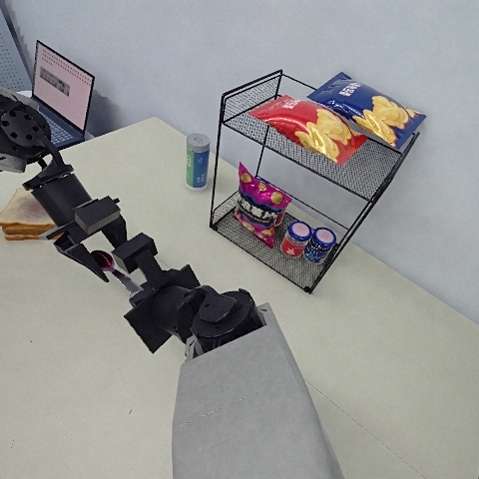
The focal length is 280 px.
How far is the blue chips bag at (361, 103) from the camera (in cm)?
51.6
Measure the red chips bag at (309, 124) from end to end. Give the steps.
Actual span ≈ 18.0 cm
Edge pixels: (270, 101), (354, 151)
Apparent span = √((354 − 270)² + (151 − 101)²) = 98 px
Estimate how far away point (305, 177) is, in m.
0.77
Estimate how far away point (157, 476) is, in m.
0.41
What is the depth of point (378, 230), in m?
0.72
